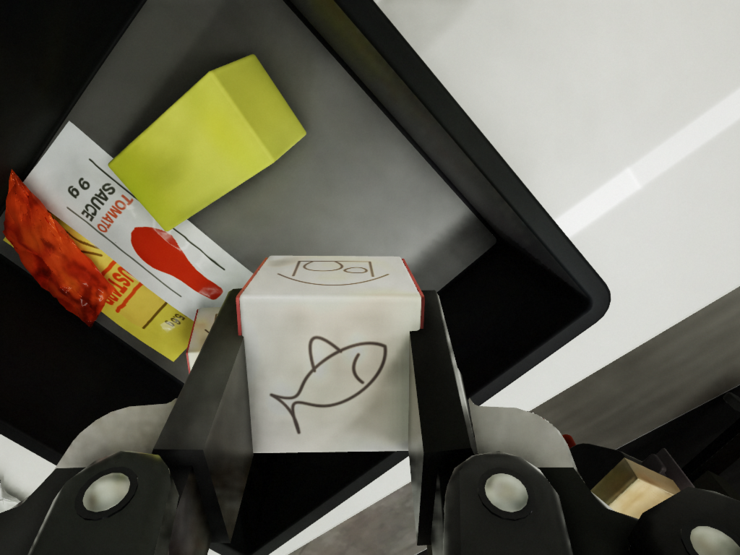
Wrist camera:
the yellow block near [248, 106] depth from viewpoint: 13.5 centimeters.
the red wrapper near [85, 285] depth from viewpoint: 17.4 centimeters.
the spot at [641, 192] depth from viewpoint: 17.1 centimeters.
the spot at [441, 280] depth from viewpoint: 18.3 centimeters.
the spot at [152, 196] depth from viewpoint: 16.0 centimeters.
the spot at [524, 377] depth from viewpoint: 20.8 centimeters.
